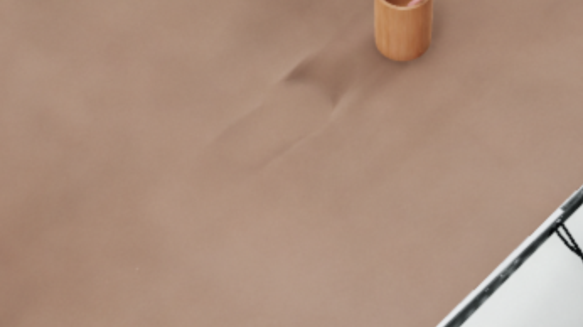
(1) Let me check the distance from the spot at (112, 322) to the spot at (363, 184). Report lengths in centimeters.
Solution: 39
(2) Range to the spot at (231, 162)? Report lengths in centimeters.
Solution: 139
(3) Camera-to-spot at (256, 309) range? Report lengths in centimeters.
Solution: 129
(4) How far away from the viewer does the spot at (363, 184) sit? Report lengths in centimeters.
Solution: 136
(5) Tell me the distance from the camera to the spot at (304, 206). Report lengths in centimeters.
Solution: 135
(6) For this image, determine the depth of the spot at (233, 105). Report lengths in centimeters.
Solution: 144
